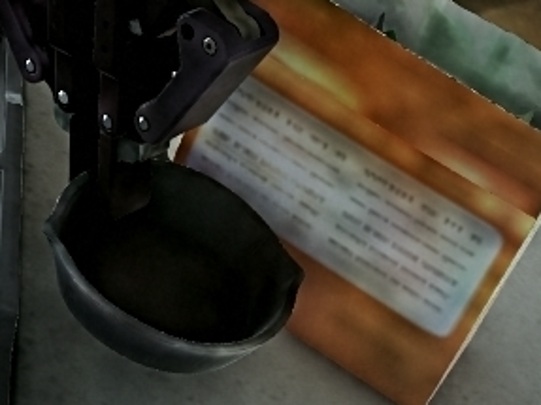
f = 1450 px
Q1. What depth would a depth sensor at the camera report for the small black skillet at pixel (206, 253)? Tell me briefly.
A1. Roughly 56.1 centimetres.

Q2. Depth comparison between pixel (12, 332) and pixel (436, 14): which is farther? Tell me briefly.
A2. It would be pixel (436, 14).

Q3. How far away does pixel (140, 178) sit from the point where this was shot? Tell me briefly.
A3. Approximately 53.7 centimetres.

